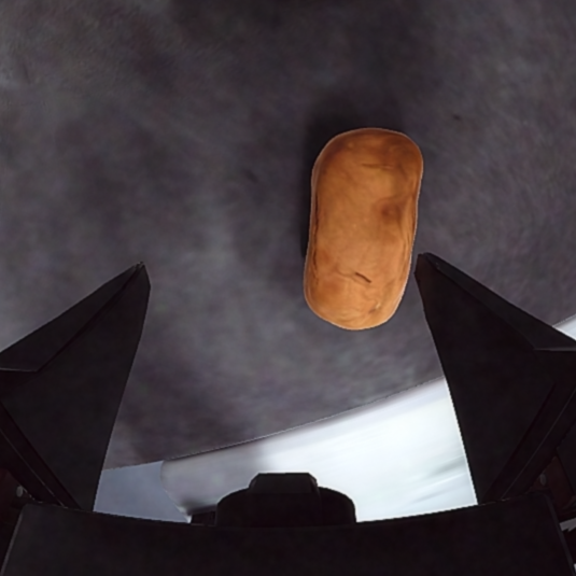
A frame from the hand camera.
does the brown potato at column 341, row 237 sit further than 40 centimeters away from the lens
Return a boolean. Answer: False
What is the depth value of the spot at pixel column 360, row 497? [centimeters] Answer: About 28.5 centimeters.
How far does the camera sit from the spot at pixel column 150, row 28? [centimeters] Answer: 18.3 centimeters.
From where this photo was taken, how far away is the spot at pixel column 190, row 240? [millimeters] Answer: Around 225 millimeters.
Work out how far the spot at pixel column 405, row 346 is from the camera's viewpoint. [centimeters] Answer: I'd estimate 24.2 centimeters.
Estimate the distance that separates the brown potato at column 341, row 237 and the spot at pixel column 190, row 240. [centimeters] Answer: About 9.4 centimeters apart.
